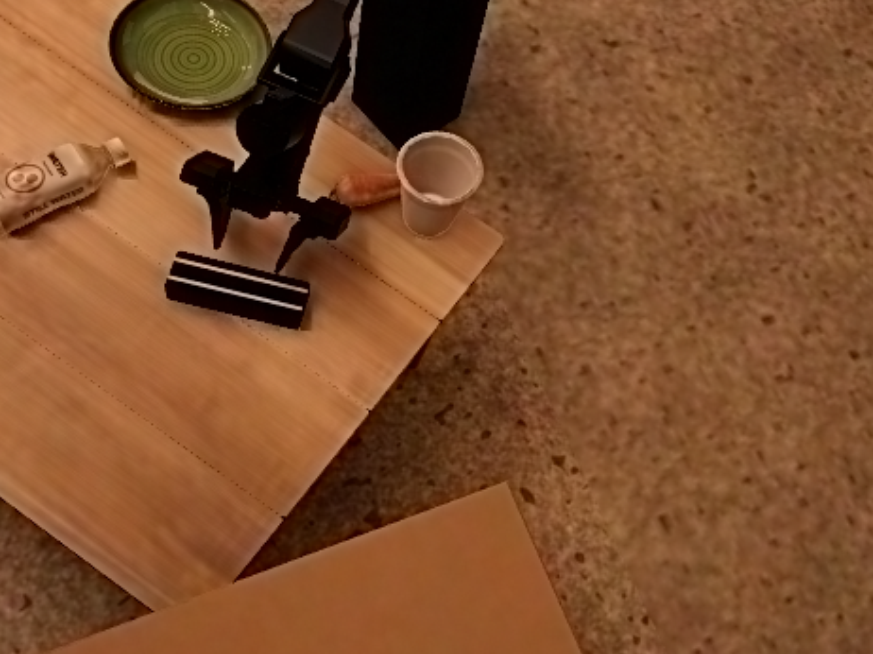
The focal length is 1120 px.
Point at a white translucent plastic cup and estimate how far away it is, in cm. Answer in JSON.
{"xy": [445, 180], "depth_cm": 143.7}
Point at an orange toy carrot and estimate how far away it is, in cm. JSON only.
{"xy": [361, 193], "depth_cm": 140.7}
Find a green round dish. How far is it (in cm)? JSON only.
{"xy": [214, 38], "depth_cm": 149.4}
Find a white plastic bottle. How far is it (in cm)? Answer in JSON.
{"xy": [0, 210], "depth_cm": 126.9}
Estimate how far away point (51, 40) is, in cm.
144.6
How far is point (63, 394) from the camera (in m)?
1.243
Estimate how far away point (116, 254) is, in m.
1.332
